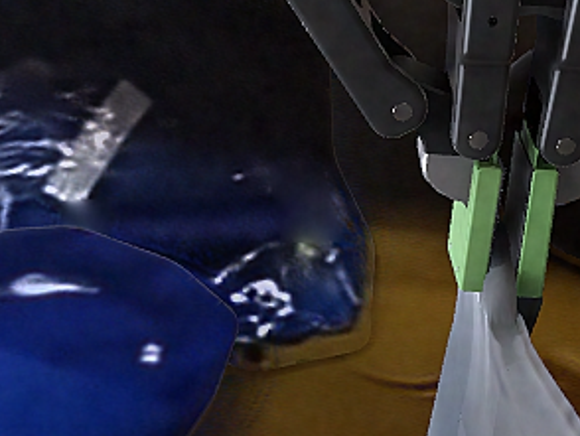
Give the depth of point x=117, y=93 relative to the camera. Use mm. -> Depth: 630 mm.
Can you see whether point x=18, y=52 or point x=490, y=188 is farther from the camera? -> Point x=18, y=52 is more distant.
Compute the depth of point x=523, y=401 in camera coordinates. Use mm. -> It's roughly 282 mm from the lens.
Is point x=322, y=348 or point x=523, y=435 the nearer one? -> Point x=523, y=435, by the look of it.
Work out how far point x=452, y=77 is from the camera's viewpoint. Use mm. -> It's 280 mm away.
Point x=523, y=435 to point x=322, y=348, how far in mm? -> Straight line: 287 mm.
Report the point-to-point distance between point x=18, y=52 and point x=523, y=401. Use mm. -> About 427 mm, straight-line.
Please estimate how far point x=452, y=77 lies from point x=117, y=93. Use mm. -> About 374 mm, straight-line.
